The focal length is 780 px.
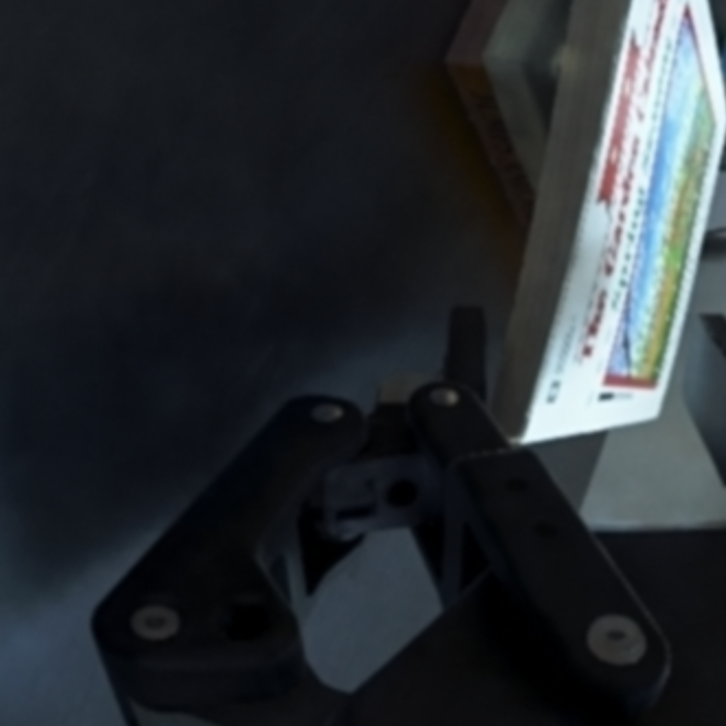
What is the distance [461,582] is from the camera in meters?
0.105

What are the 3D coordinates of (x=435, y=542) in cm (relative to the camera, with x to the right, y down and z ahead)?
(1.2, 3.0, 12.6)

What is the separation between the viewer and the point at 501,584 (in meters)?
0.089

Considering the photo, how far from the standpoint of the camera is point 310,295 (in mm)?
145

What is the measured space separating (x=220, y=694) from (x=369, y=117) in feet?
0.355

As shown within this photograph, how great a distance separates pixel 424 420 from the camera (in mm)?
117

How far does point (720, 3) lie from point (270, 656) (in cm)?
59.2

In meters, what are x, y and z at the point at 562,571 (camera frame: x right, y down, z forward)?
(0.021, 0.023, 0.081)

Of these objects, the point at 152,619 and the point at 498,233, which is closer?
the point at 152,619

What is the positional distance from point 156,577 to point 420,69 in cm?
11.7

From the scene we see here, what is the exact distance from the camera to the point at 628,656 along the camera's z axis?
0.069 meters

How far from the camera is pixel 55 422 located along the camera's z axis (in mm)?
100

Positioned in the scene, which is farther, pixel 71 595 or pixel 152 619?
pixel 71 595

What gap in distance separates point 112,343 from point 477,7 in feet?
0.381

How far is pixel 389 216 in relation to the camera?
0.162m

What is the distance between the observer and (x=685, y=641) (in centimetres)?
7.8

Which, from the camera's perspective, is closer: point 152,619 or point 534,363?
point 152,619
